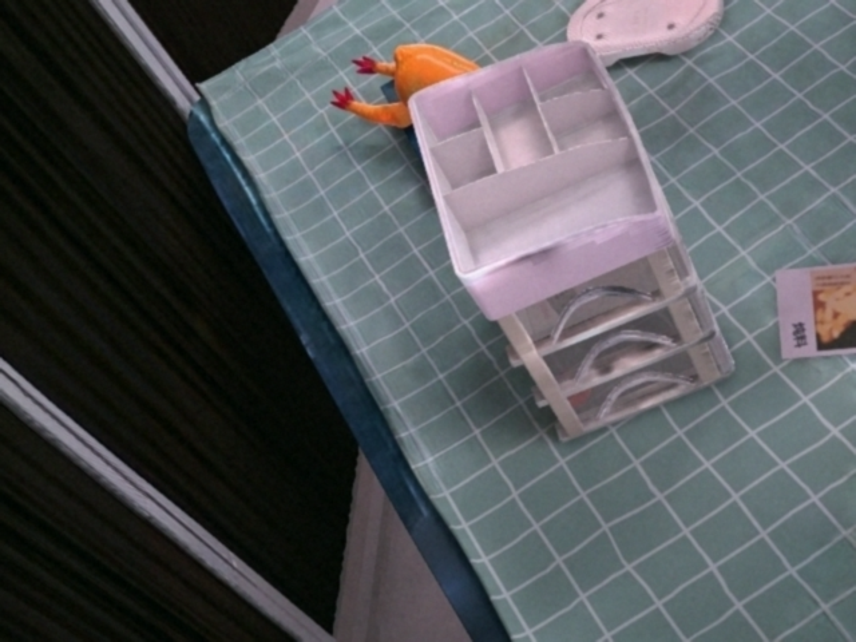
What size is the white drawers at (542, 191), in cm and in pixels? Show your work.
True size: about 31.5 cm
Edge pixels: (489, 65), (635, 414)
Apparent size = sqrt((635 - 489)^2 + (414 - 65)^2) = 378 px
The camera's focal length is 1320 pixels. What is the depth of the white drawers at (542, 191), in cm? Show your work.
Distance from the camera = focal length * true size / apparent size = 1320 * 31.5 / 378 = 110.0 cm
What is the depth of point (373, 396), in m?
1.222
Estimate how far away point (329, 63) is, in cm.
154.5
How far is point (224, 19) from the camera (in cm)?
235.5
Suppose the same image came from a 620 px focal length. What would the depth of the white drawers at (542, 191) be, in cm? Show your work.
Distance from the camera = focal length * true size / apparent size = 620 * 31.5 / 378 = 51.7 cm
